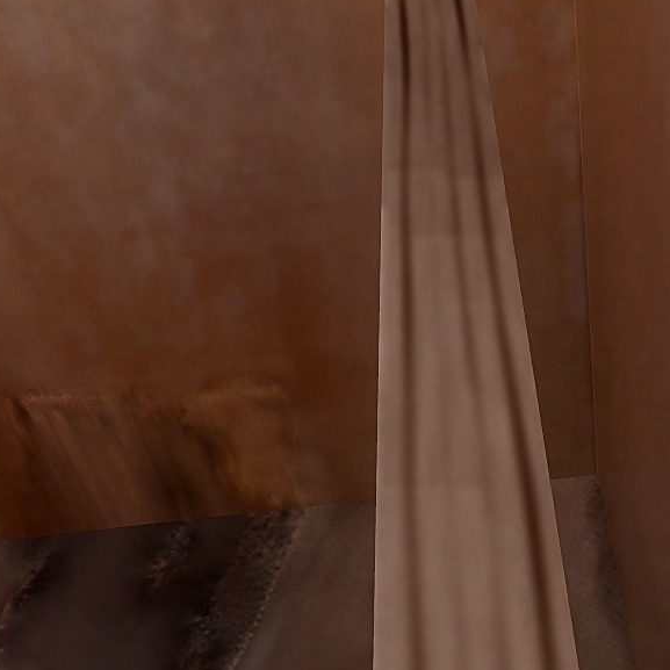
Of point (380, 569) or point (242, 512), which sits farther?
point (242, 512)

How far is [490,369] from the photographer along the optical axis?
11.1 cm

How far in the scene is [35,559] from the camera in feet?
1.57

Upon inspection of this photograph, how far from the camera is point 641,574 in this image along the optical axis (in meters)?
0.32

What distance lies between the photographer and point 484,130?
15.2 centimetres

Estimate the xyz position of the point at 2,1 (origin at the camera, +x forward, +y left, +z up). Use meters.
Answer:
(0.329, 0.101, 0.102)

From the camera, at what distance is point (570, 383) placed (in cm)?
41.8

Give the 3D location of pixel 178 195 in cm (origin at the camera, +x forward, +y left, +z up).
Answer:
(37.0, 5.4, 4.8)

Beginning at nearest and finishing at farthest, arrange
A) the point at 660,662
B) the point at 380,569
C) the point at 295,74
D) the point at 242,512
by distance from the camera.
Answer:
the point at 380,569 < the point at 660,662 < the point at 295,74 < the point at 242,512

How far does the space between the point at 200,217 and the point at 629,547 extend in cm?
18.7

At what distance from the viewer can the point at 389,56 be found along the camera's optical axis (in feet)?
0.57

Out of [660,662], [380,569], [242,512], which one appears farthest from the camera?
[242,512]

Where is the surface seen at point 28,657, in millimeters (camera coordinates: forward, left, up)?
(436, 125, -132)

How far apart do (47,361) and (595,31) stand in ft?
0.82

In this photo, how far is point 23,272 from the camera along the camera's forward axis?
0.39m

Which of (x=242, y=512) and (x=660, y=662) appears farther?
(x=242, y=512)

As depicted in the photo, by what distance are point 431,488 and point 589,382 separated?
33.2 cm

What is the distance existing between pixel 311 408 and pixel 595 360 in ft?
0.38

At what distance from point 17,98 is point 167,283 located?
0.08 metres

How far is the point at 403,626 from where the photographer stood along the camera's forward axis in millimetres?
87

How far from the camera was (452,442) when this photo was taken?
0.10 metres

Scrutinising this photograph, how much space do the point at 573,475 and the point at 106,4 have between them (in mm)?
268
